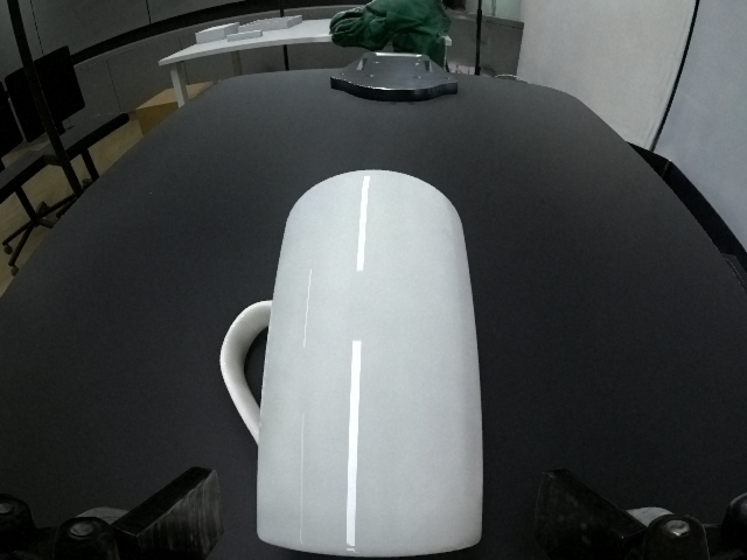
Question: the 3d offset from hand to the spot at pixel <458, 174> in hand frame
Give it in meters. Use a full sentence.
Answer: I can touch the spot at pixel <458, 174> with my fingertips by moving 0.074 m to the right, 0.177 m up and 0.189 m forward.

Question: Quick sanity check: is the spot at pixel <661, 260> closer than 0.13 m to the end effector tips?
Answer: No.

Question: My fingers vs the spot at pixel <363, 175>: how far apart, left to right, in meters? Use a full sentence.
Answer: The lateral move that lines the hand up with the spot at pixel <363, 175> is 0.005 m to the left.

Question: Advance the TCP 0.078 m along its approach direction: would it remain short of the spot at pixel <363, 175>?
Answer: No.

